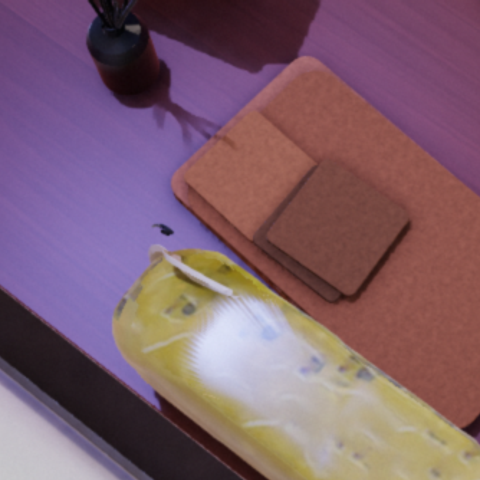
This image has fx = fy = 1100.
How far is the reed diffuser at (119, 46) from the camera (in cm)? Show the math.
True size ~ 6.2 cm
Edge pixels: (92, 57), (149, 35)
Size in the image = sqrt((149 - 92)**2 + (57 - 35)**2) = 61 px
Depth = focal length * true size / size in the image = 1100 * 6.2 / 61 = 111.8 cm
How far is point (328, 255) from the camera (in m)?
1.074
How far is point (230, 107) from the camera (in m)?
1.167
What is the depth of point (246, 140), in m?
1.120
